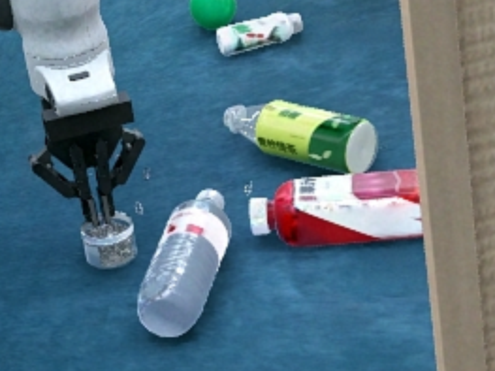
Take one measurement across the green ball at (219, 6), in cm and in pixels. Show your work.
True size ~ 6.2 cm
Edges: (190, 6), (236, 6)
Apparent size = 236 - 190 = 46 px
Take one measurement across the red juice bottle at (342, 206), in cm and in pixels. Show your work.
True size ~ 7.4 cm
Edges: (340, 175), (346, 242)
Apparent size = sqrt((346 - 340)**2 + (242 - 175)**2) = 67 px
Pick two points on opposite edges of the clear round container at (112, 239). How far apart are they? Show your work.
True size ~ 5.6 cm
Edges: (85, 246), (135, 235)
Apparent size = sqrt((135 - 85)**2 + (246 - 235)**2) = 51 px
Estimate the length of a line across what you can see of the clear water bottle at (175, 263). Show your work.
True size ~ 6.7 cm
Edges: (154, 255), (214, 280)
Apparent size = sqrt((214 - 154)**2 + (280 - 255)**2) = 65 px
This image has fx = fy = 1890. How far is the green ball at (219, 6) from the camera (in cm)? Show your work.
Distance from the camera = focal length * true size / apparent size = 1890 * 6.2 / 46 = 254.7 cm
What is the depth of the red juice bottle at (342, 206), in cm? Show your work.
Distance from the camera = focal length * true size / apparent size = 1890 * 7.4 / 67 = 208.7 cm
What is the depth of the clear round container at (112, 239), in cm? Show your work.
Distance from the camera = focal length * true size / apparent size = 1890 * 5.6 / 51 = 207.5 cm
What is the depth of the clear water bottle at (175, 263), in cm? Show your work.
Distance from the camera = focal length * true size / apparent size = 1890 * 6.7 / 65 = 194.8 cm
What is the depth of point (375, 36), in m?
2.484
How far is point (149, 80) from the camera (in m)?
2.461
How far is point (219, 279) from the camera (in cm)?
203.2
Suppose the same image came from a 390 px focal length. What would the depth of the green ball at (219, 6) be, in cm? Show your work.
Distance from the camera = focal length * true size / apparent size = 390 * 6.2 / 46 = 52.6 cm
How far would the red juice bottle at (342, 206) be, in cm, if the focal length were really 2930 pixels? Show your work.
Distance from the camera = focal length * true size / apparent size = 2930 * 7.4 / 67 = 323.6 cm
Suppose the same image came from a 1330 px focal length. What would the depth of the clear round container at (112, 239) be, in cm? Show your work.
Distance from the camera = focal length * true size / apparent size = 1330 * 5.6 / 51 = 146.0 cm
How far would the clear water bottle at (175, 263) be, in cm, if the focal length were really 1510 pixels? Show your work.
Distance from the camera = focal length * true size / apparent size = 1510 * 6.7 / 65 = 155.6 cm
